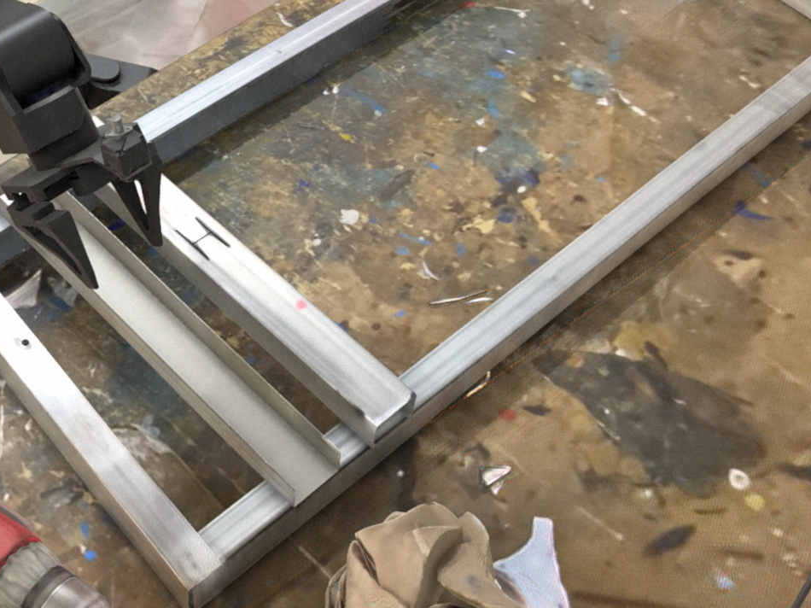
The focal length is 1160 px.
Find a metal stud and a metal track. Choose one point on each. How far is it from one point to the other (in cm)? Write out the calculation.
Metal stud: pixel (335, 359), depth ≈ 102.5 cm
Metal track: pixel (221, 391), depth ≈ 104.2 cm
Offset across the image ≈ 10.6 cm
Depth offset = 104.2 − 102.5 = 1.7 cm
Total distance = √(offset across the image² + depth offset²) = √(10.6² + 1.7²) = 10.7 cm
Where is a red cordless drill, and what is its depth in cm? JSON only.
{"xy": [5, 564], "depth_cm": 74.5}
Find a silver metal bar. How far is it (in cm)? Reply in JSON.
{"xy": [173, 540], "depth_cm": 95.2}
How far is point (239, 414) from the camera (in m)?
1.028
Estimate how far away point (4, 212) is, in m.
1.139
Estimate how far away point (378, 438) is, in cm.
102.2
